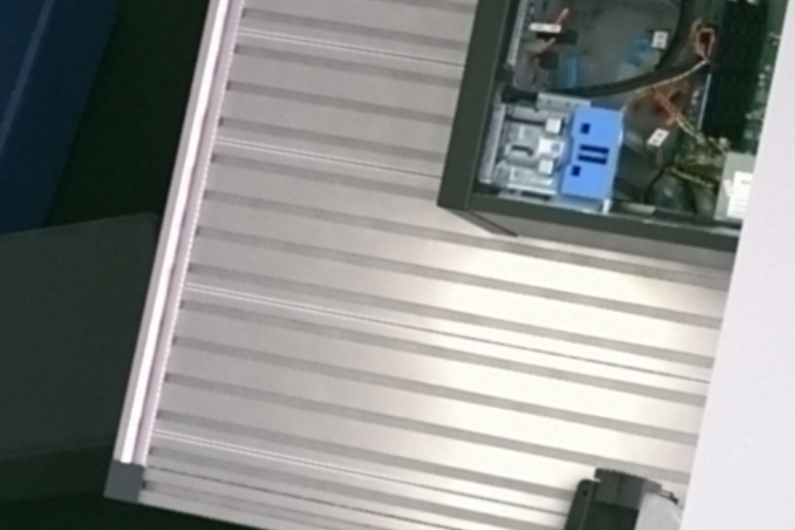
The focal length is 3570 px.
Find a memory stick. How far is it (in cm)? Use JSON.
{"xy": [709, 87], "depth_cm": 360.3}
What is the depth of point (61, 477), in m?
4.56
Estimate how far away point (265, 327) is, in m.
3.79
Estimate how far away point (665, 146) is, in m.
3.65
